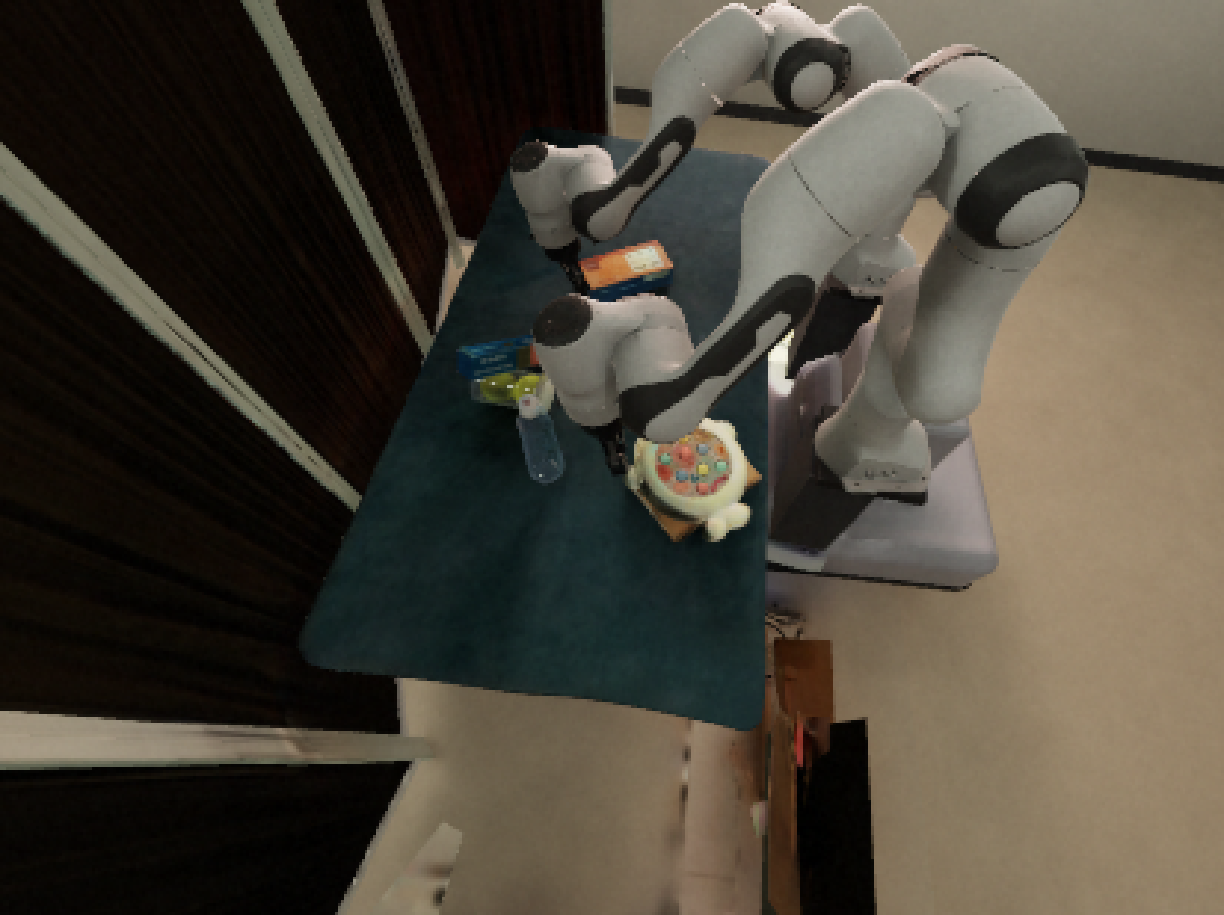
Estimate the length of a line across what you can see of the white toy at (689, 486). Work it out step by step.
True span ~ 18.5 cm
Endpoints: (646, 499), (746, 469)
Apparent span = sqrt((746 - 646)**2 + (499 - 469)**2) = 104 px
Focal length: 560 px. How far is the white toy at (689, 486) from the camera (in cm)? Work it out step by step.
Depth = focal length * true span / apparent span = 560 * 18.5 / 104 = 99.6 cm
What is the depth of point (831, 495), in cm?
111.6
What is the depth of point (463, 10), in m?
1.443
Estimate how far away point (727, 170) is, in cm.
154.8
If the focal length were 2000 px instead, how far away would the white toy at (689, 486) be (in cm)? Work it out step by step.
Depth = focal length * true span / apparent span = 2000 * 18.5 / 104 = 355.8 cm
